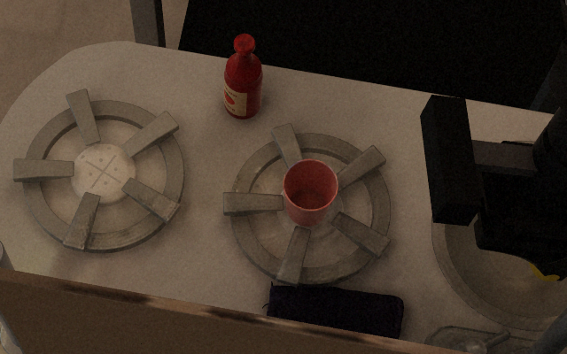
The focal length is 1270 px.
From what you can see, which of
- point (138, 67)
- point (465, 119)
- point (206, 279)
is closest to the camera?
point (465, 119)

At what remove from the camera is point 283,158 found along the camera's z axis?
1.033m

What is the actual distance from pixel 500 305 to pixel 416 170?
0.131 metres

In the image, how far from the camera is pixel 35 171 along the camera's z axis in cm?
101.2

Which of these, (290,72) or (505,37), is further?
(505,37)

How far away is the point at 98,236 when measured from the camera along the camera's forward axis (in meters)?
1.010

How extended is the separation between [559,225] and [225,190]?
28.5 centimetres

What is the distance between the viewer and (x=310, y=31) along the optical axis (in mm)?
1654

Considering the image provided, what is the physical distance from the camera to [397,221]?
3.397 ft

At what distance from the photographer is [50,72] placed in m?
1.071

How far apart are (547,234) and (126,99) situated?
1.237 feet

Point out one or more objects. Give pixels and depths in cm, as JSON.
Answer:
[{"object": "red cup", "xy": [306, 203], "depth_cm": 102.0}]

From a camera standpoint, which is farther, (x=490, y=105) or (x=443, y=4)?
(x=443, y=4)

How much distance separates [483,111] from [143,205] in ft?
0.979

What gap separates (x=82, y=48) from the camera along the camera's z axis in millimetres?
1080

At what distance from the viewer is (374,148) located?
1.033 metres

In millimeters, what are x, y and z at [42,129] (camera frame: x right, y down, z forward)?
(-197, -39, 1041)

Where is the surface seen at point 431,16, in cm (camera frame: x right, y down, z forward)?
(19.5, -21.1, 167.0)
